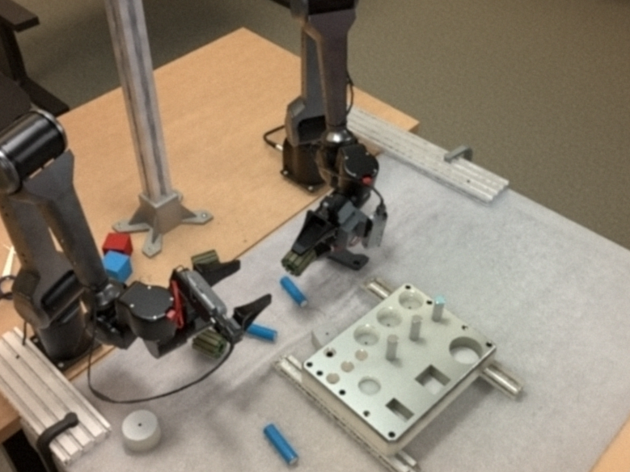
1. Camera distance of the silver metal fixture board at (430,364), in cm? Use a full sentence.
In this image, the depth of the silver metal fixture board at (430,364) is roughly 108.6 centimeters.
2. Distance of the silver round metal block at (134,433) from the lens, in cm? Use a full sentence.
From the lens, the silver round metal block at (134,433) is about 103.5 centimeters away.
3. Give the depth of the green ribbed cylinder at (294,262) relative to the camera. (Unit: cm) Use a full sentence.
In camera coordinates, the green ribbed cylinder at (294,262) has a depth of 114.7 centimeters.
